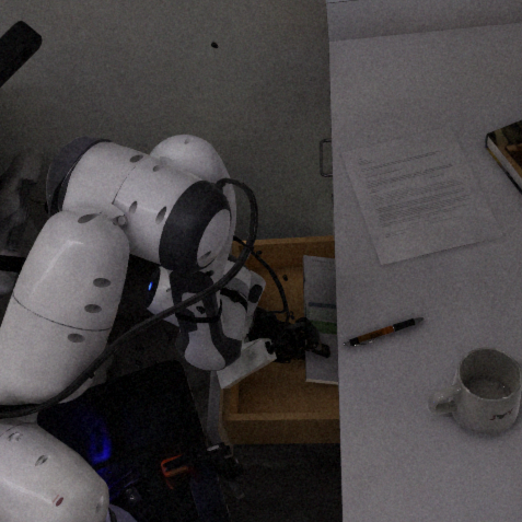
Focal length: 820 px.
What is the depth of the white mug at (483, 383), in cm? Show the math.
Physical size ~ 13.2 cm
Endpoints: (463, 426), (500, 349)
Size in pixels = sqrt((500 - 463)**2 + (426 - 349)**2) = 85 px
Depth = focal length * physical size / size in pixels = 820 * 13.2 / 85 = 127.3 cm
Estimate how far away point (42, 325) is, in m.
0.819
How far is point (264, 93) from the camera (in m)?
1.965
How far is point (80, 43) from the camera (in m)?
1.877
